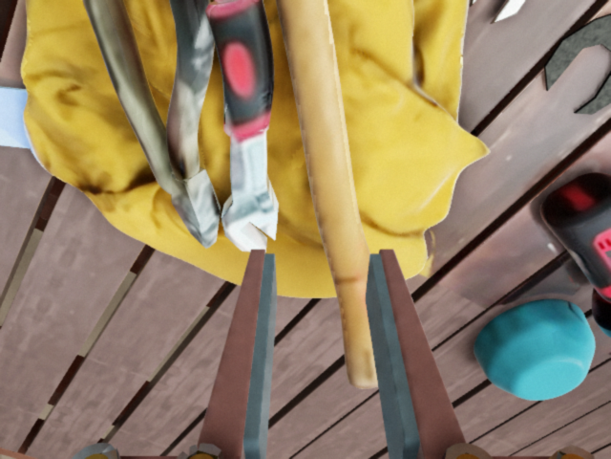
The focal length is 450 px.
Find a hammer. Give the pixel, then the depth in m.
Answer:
(312, 104), 0.203 m

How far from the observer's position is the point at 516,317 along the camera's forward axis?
1.303ft

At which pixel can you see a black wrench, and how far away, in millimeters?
(566, 48), 273 millimeters

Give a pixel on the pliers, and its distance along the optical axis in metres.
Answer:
(184, 184), 0.236 metres

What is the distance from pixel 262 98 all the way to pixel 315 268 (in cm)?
13.2

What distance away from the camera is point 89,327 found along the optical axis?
16.52 inches

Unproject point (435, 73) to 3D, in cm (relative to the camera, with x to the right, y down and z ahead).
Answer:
(7.7, -9.2, 26.5)

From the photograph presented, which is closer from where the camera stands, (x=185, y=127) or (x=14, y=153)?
(x=185, y=127)

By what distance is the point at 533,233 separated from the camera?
358 mm

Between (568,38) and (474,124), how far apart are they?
7.0cm

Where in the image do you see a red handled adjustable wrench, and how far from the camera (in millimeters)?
(240, 51), 197 millimeters

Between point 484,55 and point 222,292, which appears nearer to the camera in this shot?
point 484,55

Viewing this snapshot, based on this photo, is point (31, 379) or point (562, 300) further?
point (31, 379)

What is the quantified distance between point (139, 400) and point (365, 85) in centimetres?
43.8

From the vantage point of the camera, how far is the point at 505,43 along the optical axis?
274 millimetres

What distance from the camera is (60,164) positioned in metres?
0.303

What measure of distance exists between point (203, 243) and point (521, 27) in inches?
8.94

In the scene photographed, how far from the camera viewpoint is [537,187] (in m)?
0.341

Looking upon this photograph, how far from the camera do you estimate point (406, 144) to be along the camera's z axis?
253 millimetres

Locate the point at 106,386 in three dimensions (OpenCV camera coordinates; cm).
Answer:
(-20.8, 16.4, 47.2)

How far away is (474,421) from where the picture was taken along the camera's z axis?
0.511m
